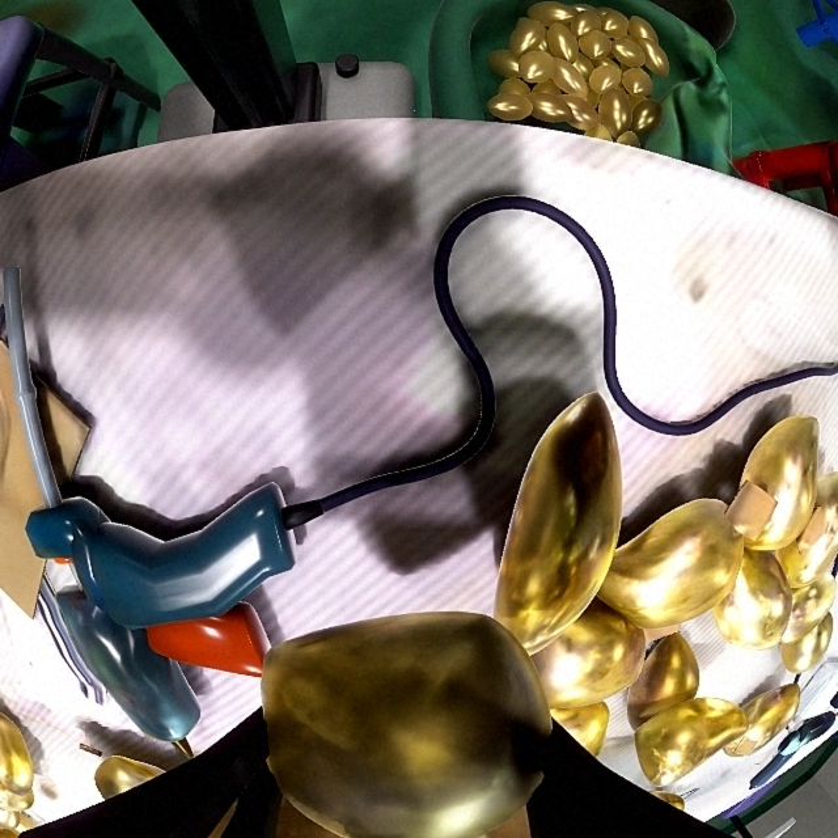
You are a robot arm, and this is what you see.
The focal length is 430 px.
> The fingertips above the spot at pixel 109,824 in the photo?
yes
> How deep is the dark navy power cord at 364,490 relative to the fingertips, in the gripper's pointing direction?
approximately 82 millimetres
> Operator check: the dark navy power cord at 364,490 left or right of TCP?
left
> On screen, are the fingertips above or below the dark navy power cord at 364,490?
below
